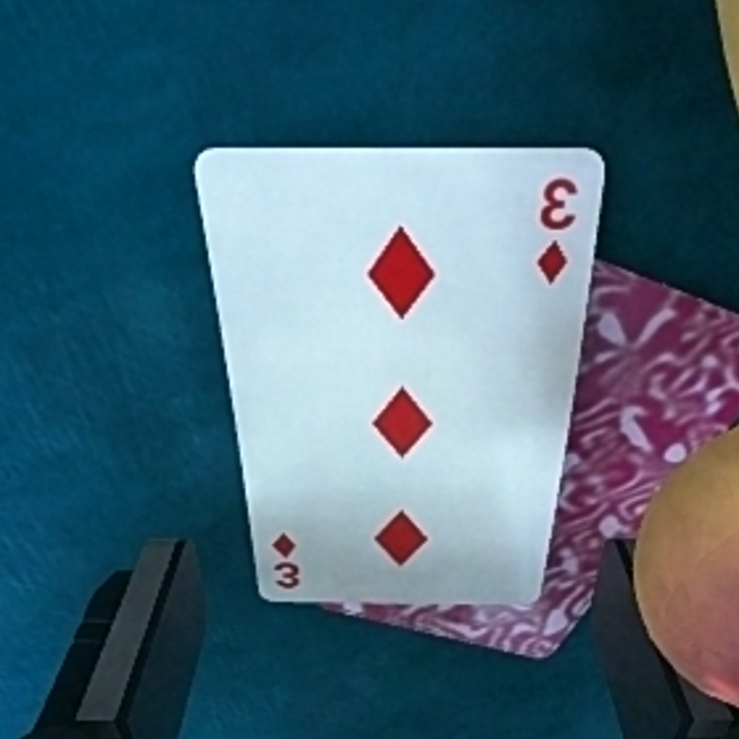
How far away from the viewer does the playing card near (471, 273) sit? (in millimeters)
Estimated at 114 mm.
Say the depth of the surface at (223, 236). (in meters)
The depth is 0.113 m.
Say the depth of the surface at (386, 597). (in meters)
That's 0.145 m.
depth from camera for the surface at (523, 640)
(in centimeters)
About 15.8 cm.
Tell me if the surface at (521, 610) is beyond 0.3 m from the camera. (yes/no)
No
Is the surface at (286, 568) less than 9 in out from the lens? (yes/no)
Yes
